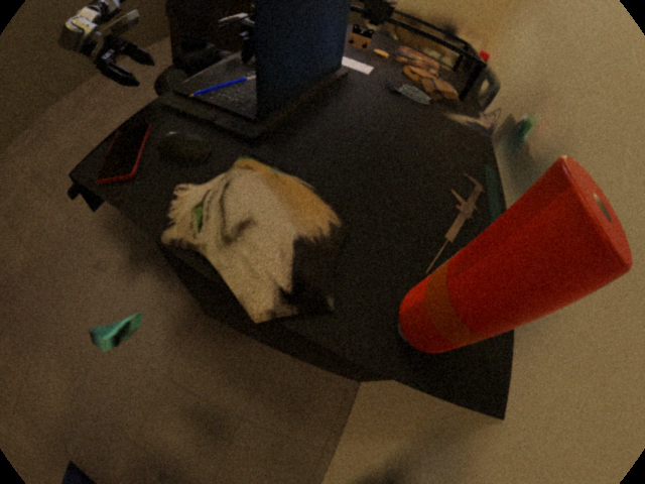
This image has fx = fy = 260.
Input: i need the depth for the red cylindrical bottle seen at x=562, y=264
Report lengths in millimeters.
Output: It's roughly 102 mm from the lens.
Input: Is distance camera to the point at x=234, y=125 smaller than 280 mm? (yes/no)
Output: no
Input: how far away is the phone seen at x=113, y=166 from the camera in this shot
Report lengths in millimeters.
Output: Depth: 327 mm.
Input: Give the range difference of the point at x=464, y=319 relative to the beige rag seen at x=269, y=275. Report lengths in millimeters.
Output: Looks like -113 mm.
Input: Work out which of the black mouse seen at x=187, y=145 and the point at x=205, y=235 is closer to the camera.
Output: The point at x=205, y=235, it seems.
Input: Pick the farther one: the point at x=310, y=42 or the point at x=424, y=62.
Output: It's the point at x=424, y=62.
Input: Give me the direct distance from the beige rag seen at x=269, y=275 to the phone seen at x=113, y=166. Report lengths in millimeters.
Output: Around 329 mm.
